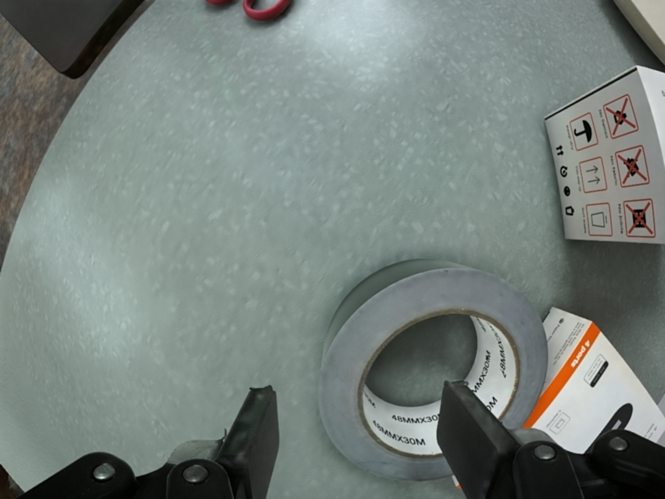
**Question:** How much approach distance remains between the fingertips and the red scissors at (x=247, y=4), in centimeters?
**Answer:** About 7.8 cm

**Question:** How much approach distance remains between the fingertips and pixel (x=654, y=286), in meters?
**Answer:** About 0.082 m

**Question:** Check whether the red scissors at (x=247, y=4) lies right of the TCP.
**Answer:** No

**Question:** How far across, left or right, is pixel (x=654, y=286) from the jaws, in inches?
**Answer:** Right by 10.7 in

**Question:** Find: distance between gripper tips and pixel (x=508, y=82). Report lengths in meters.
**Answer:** About 0.211 m

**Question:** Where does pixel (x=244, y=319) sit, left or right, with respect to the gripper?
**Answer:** Left

